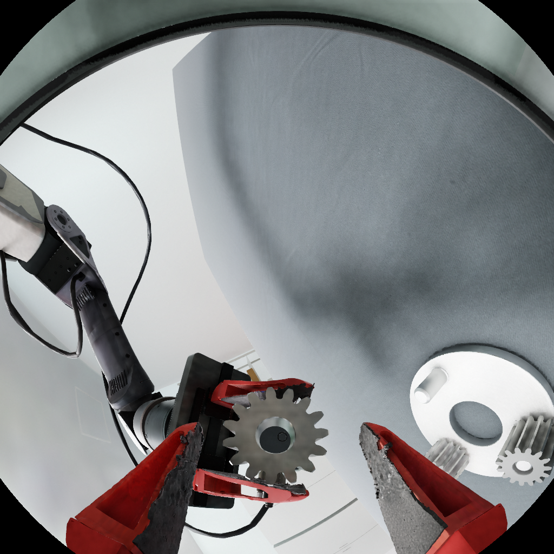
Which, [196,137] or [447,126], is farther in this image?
[196,137]

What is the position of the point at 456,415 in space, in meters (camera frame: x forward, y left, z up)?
(0.129, -0.147, -0.113)

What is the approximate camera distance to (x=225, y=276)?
789mm

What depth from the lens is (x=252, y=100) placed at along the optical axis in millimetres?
231

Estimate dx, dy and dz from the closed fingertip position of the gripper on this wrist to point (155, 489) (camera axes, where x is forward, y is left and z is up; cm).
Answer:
(-4.2, 3.3, 1.4)

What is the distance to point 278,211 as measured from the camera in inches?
11.23

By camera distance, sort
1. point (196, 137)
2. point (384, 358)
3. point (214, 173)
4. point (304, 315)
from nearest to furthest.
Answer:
1. point (384, 358)
2. point (304, 315)
3. point (214, 173)
4. point (196, 137)

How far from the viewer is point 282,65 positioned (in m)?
0.16

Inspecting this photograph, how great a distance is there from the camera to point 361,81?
111 millimetres

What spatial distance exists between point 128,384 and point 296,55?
0.37 meters

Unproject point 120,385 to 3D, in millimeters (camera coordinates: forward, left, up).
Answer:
(214, 184, -128)

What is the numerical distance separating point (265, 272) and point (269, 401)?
0.33m

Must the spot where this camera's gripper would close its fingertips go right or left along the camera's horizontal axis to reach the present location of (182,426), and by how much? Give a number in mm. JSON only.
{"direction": "left", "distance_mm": 39}

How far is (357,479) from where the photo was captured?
381 millimetres

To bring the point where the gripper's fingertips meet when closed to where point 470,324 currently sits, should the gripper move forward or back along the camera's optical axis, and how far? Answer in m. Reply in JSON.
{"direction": "forward", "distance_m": 0.032}

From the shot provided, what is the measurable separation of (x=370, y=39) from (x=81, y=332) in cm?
38.4

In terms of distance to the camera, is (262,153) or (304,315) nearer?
(262,153)

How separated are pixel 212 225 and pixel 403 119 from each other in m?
0.64

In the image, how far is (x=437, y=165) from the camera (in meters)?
0.10

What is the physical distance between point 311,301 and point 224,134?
31.0cm

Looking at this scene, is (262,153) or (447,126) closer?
(447,126)

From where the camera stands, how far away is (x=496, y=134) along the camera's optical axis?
6.0 cm

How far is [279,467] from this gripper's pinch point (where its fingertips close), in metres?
0.01

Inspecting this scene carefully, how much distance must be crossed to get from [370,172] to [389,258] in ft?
0.21

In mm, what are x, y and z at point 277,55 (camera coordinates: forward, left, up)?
(157, -1, 215)

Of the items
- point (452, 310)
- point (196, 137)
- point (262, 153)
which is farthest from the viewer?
point (196, 137)

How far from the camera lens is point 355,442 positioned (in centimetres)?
32.4
